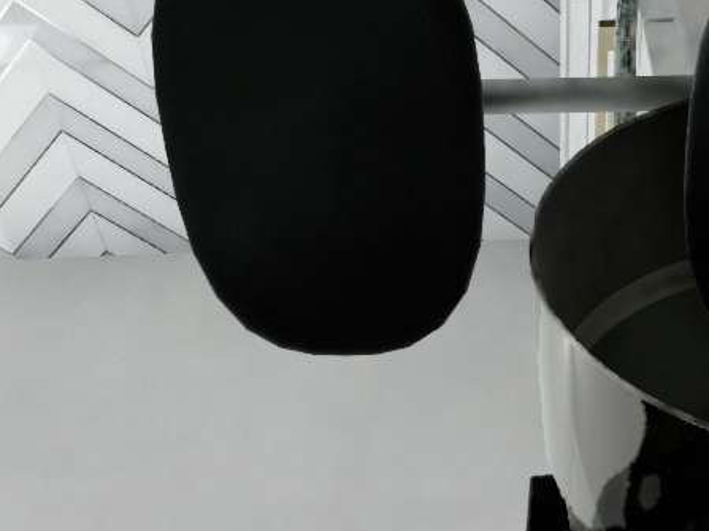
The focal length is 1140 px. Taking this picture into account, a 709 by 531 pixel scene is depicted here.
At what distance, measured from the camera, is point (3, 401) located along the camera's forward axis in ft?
5.715

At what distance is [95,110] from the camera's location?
1.767 meters

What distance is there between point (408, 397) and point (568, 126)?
454 millimetres

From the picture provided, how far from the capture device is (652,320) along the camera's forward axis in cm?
16.2

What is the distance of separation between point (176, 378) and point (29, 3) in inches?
21.98

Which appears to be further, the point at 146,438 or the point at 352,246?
the point at 146,438

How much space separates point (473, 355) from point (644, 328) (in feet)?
5.050

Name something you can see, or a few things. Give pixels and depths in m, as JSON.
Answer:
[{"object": "dish rack", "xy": [343, 38], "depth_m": 0.127}]

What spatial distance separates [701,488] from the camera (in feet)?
0.339

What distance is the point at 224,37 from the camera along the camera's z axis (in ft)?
0.424

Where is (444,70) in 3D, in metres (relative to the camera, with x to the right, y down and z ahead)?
(0.010, -0.022, 0.127)

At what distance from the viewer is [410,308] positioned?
0.470 ft

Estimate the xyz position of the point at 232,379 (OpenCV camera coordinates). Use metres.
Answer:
(-0.175, 0.169, 1.717)

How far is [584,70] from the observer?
3.472 ft

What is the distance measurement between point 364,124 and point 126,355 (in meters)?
1.691

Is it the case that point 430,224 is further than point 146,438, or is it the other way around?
point 146,438

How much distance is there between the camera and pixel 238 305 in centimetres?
14.6
